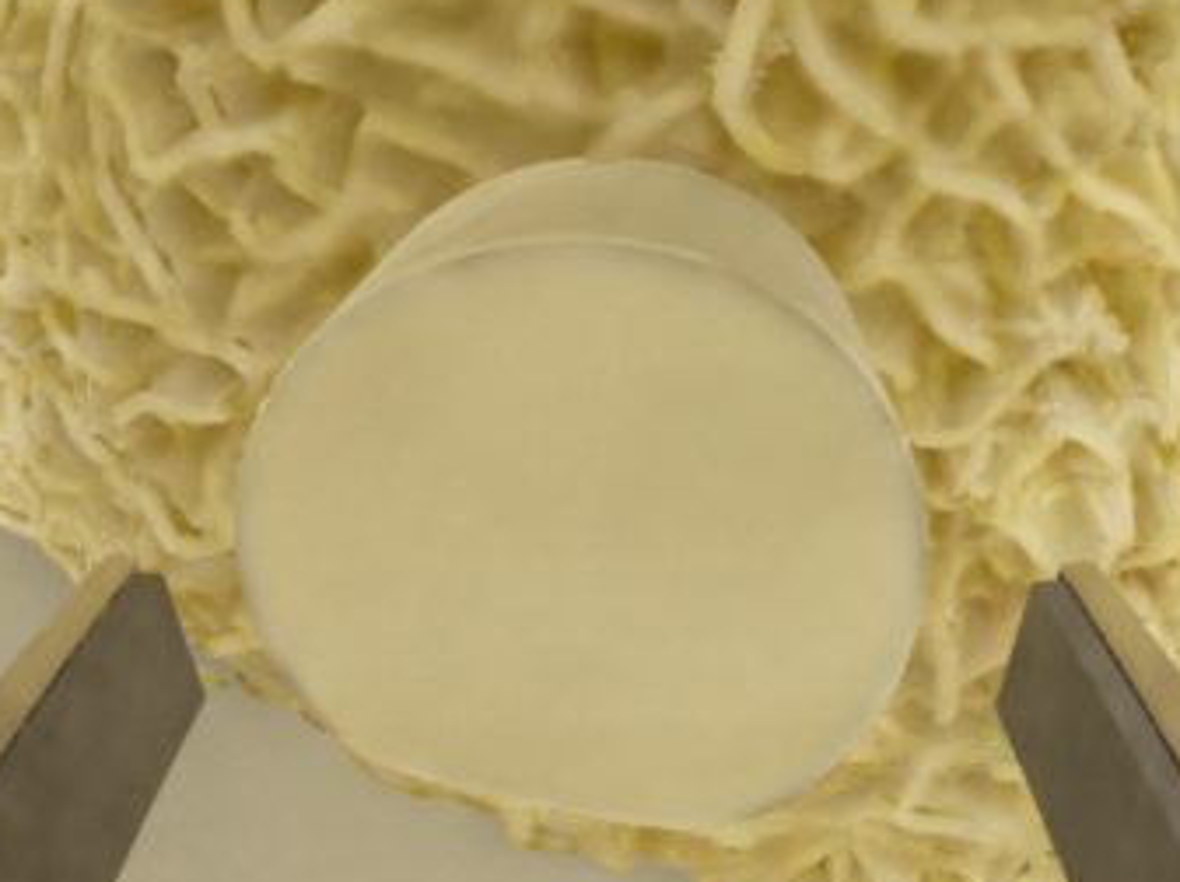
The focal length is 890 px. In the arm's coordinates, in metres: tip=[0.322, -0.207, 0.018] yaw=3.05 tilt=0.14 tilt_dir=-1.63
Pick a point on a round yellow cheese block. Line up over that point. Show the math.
Round yellow cheese block: pixel (432, 526)
Where the gripper would land: (593, 632)
Error right in the image: about -0.015 m
Error up in the image: about 0.012 m
Image right, in the arm's axes = (cos(yaw), sin(yaw)) = (cos(3.05), sin(3.05)) = (-0.996, 0.091)
Image up, in the arm's axes = (-sin(yaw), cos(yaw)) = (-0.091, -0.996)
Move = error right * image right + error up * image up = -0.015 * (-0.996, 0.091) + 0.012 * (-0.091, -0.996) = (0.014, -0.013) m
Target = tip + move = (0.322, -0.207) + (0.014, -0.013) = (0.336, -0.220) m
Distance to move = sqrt(0.014^2 + (-0.013)^2) = 0.019 m
Lined up before moving (within 0.02 m)? 0.019 < 0.02, so yes
